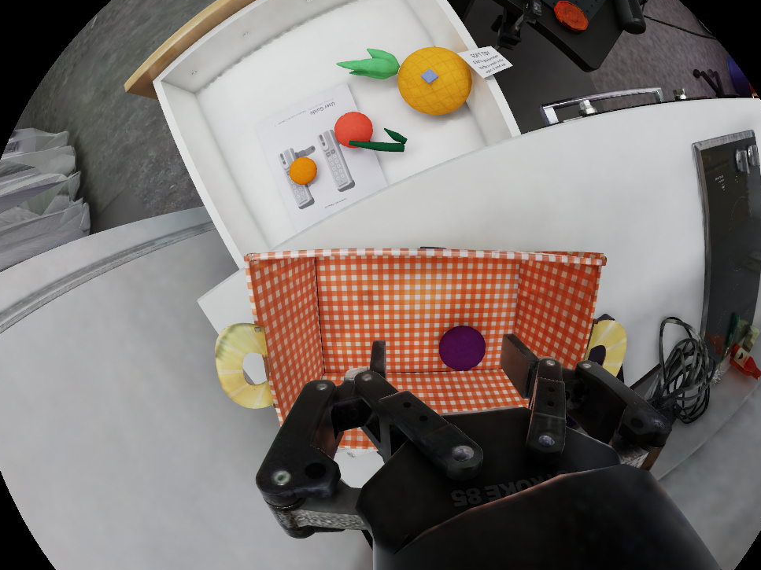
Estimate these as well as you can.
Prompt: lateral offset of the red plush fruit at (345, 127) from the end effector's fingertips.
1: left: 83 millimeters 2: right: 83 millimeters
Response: 1

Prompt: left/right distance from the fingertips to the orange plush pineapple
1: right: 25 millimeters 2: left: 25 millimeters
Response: 1

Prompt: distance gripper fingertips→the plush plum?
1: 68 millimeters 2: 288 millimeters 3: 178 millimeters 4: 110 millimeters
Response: 4

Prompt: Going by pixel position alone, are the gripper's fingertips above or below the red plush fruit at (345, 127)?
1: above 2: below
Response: 2

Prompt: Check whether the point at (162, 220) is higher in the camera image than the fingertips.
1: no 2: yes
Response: 2

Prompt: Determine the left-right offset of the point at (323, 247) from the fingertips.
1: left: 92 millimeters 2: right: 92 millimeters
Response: 1

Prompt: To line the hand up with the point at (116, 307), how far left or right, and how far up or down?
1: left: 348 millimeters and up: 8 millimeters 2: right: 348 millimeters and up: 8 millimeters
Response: 1

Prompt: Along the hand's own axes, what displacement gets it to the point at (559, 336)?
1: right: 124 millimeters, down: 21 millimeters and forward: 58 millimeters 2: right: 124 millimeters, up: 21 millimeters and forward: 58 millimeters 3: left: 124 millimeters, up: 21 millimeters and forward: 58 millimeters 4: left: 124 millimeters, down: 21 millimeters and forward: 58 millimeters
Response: 1

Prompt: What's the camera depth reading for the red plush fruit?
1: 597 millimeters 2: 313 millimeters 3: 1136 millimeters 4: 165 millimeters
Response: 2

